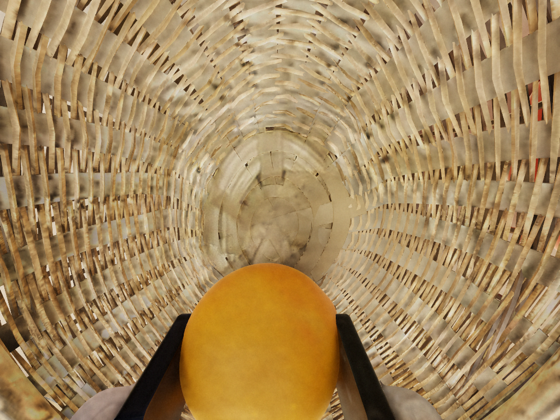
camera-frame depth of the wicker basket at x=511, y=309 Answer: roughly 70 mm
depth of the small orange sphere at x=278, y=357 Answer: roughly 62 mm
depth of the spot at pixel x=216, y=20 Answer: roughly 63 mm
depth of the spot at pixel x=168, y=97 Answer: roughly 75 mm
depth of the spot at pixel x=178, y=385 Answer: roughly 69 mm
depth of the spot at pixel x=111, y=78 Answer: roughly 64 mm
